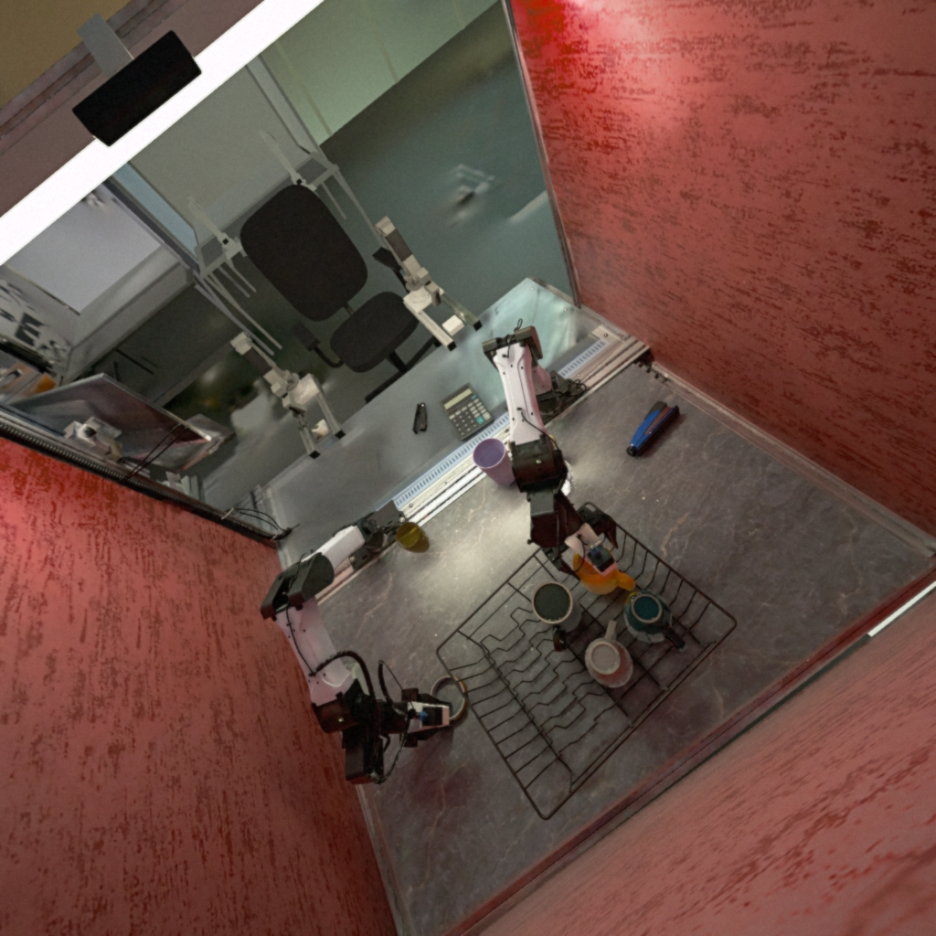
Farther one, the purple cup seen at (494, 460) or the black dish rack seen at (682, 678)?
[a] the black dish rack
[b] the purple cup
b

Depth to the calculator, please.
[a] 242.9 cm
[b] 124.0 cm
b

What's the depth of the cup seen at (561, 619) in this frame?
[a] 77.1 cm
[b] 54.4 cm
a

How much distance separates the camera from the white cup seen at (608, 672)?
[a] 69.6 cm
[b] 43.1 cm
a

For a two-finger grasp, how wide is the calculator?
[a] 21.6 cm
[b] 6.0 cm
[c] 11.4 cm
[d] 41.2 cm
c

